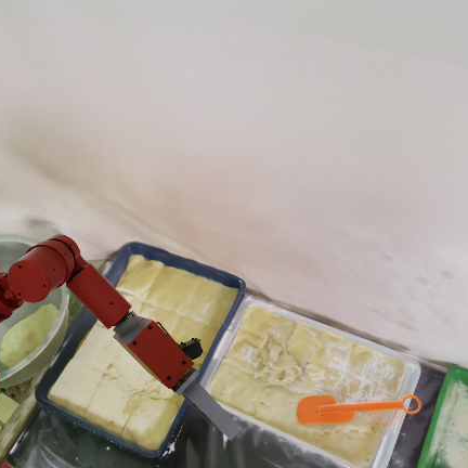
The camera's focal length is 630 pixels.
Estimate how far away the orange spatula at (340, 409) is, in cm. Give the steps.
Real span: about 18.3 cm
Opposite edges: (297, 410), (421, 408)
Apparent span = sqrt((421 - 297)^2 + (410 - 408)^2) = 124 px
Depth = focal length * real span / apparent span = 630 * 18.3 / 124 = 93.0 cm
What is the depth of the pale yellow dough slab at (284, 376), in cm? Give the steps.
Real span: about 27.3 cm
Opposite edges: (226, 354), (389, 417)
Apparent span = sqrt((389 - 226)^2 + (417 - 354)^2) = 175 px
Depth = focal length * real span / apparent span = 630 * 27.3 / 175 = 98.3 cm
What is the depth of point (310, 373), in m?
1.001
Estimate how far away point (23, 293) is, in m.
0.732
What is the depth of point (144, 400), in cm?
103.7
